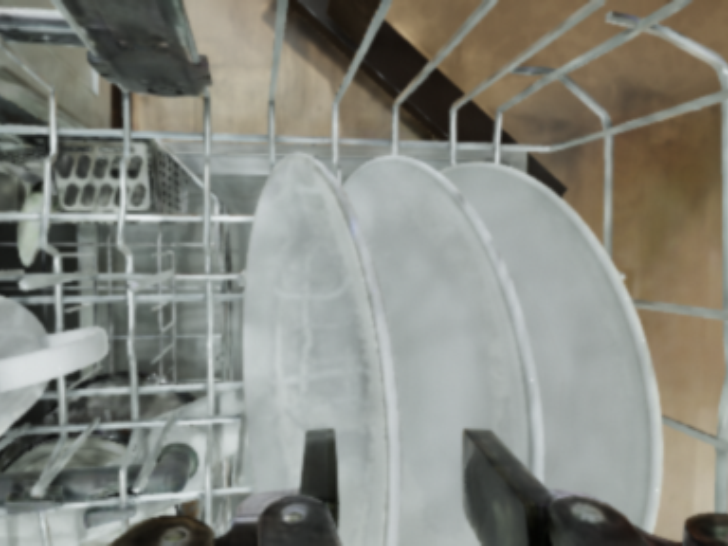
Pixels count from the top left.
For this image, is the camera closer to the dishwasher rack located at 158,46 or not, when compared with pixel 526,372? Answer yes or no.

No

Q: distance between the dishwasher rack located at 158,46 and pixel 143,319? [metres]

About 0.541 metres

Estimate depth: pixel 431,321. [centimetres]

About 19.4 centimetres

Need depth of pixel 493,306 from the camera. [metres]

About 0.150 metres

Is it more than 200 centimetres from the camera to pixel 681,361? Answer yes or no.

No

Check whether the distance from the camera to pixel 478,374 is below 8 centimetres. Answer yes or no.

No

